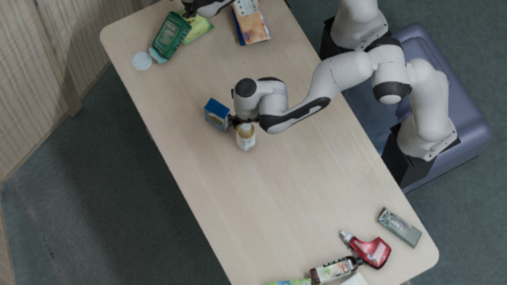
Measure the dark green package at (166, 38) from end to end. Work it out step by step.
True size ≈ 18.7 cm
Opposite edges: (153, 58), (182, 18)
Size in pixels = √((182 - 153)² + (58 - 18)²) = 49 px
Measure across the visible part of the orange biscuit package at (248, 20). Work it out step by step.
True size ≈ 10.0 cm
Opposite edges: (239, 24), (263, 15)
Size in pixels = √((263 - 239)² + (24 - 15)²) = 26 px
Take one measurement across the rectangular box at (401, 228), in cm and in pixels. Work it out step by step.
True size ≈ 16.5 cm
Opposite edges: (380, 213), (418, 241)
Size in pixels = √((418 - 380)² + (241 - 213)²) = 47 px
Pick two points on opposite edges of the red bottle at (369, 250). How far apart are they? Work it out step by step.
True size ≈ 9.9 cm
Opposite edges: (362, 258), (381, 238)
Size in pixels = √((381 - 362)² + (258 - 238)²) = 28 px
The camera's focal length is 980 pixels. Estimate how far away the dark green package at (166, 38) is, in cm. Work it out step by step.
Distance = focal length × true size / size in pixels = 980 × 18.7 / 49 = 374.0 cm
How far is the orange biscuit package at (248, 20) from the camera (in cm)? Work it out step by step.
Distance = focal length × true size / size in pixels = 980 × 10.0 / 26 = 376.9 cm
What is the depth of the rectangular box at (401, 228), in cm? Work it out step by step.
Distance = focal length × true size / size in pixels = 980 × 16.5 / 47 = 344.0 cm
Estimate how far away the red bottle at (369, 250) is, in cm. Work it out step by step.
Distance = focal length × true size / size in pixels = 980 × 9.9 / 28 = 346.5 cm
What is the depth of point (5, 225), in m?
4.225
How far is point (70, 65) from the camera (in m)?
4.129
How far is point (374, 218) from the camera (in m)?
3.527
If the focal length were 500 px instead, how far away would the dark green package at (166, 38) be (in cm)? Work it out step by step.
Distance = focal length × true size / size in pixels = 500 × 18.7 / 49 = 190.8 cm
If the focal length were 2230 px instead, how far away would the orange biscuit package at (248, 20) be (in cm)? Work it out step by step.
Distance = focal length × true size / size in pixels = 2230 × 10.0 / 26 = 857.7 cm
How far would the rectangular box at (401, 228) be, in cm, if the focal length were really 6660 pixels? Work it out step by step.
Distance = focal length × true size / size in pixels = 6660 × 16.5 / 47 = 2338.1 cm
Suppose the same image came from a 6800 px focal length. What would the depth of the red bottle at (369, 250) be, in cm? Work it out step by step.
Distance = focal length × true size / size in pixels = 6800 × 9.9 / 28 = 2404.3 cm
